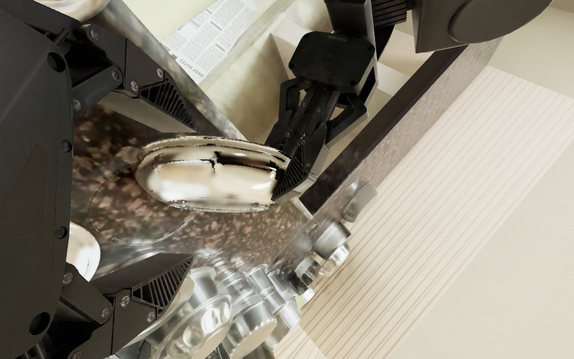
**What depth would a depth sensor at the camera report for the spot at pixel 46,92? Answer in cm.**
6.5 cm.

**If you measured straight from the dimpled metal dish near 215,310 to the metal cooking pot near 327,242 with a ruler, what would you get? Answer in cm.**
83.1 cm.

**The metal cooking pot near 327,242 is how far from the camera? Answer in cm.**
127.5 cm.

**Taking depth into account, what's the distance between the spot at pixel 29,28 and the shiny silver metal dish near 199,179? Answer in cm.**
16.1 cm.

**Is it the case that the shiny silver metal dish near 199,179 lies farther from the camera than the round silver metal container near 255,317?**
No.

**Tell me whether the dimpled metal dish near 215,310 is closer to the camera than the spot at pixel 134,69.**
No.

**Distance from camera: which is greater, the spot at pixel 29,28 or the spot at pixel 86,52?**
The spot at pixel 86,52.

